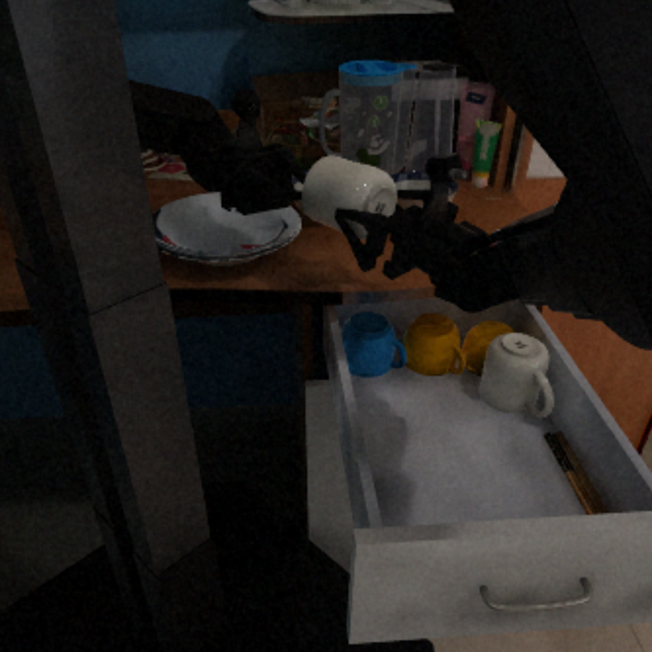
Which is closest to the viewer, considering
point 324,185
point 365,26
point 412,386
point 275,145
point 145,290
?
point 145,290

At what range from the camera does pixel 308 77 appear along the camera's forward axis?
1.342 meters

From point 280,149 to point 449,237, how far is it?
27.4 cm

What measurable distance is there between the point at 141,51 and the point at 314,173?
740mm

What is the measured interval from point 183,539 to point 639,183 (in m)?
0.583

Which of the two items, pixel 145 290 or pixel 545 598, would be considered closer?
pixel 145 290

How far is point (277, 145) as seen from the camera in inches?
33.40

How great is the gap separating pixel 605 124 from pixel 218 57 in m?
1.154

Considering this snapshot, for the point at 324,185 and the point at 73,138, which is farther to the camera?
the point at 324,185

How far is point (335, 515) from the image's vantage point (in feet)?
3.902

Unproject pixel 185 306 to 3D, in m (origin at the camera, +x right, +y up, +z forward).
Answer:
(-0.342, 0.045, 1.528)

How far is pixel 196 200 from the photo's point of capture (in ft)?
3.341

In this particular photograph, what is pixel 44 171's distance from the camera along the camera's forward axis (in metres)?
0.450

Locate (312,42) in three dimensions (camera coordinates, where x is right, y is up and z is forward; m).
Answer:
(-0.030, 0.575, 1.322)

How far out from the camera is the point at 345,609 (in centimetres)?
103.3

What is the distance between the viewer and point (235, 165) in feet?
2.657

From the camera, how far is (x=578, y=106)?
0.321 metres
